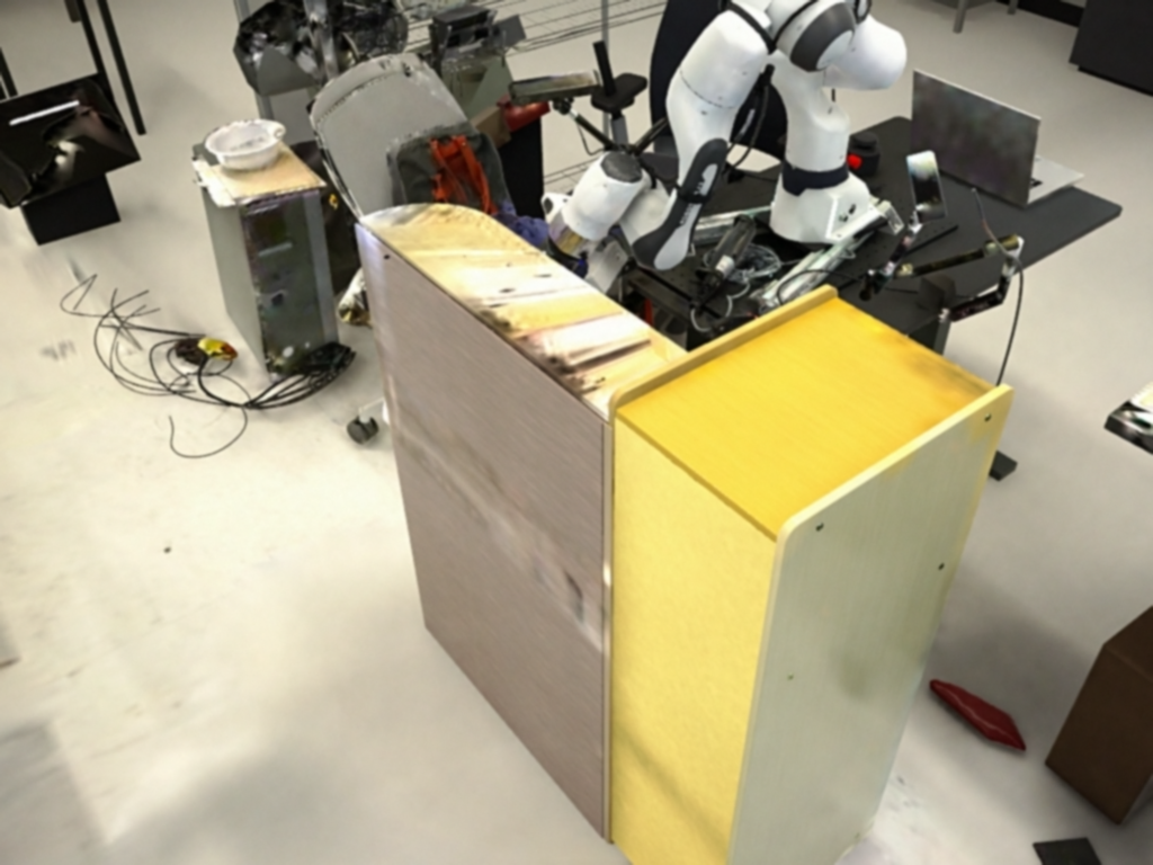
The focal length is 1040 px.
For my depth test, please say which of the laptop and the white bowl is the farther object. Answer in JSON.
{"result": "white bowl"}
